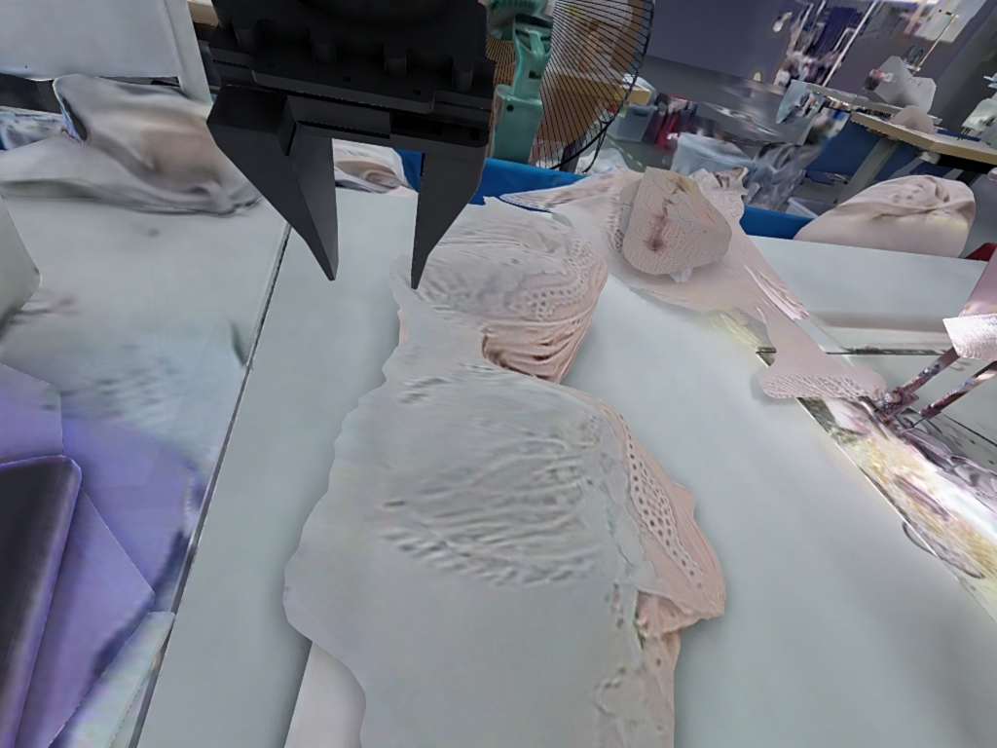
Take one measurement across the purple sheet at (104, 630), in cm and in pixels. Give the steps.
True size ≈ 4.0 cm
Opposite edges: (47, 616), (161, 645)
Size in pixels = sqrt((161 - 47)^2 + (645 - 616)^2) = 118 px
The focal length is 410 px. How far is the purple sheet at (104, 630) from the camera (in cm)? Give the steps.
Depth = focal length * true size / size in pixels = 410 * 4.0 / 118 = 13.9 cm
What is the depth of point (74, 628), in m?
0.143
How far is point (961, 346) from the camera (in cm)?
25.9
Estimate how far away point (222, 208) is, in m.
0.352
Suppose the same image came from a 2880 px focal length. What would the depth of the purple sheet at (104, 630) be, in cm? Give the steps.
Depth = focal length * true size / size in pixels = 2880 * 4.0 / 118 = 97.6 cm
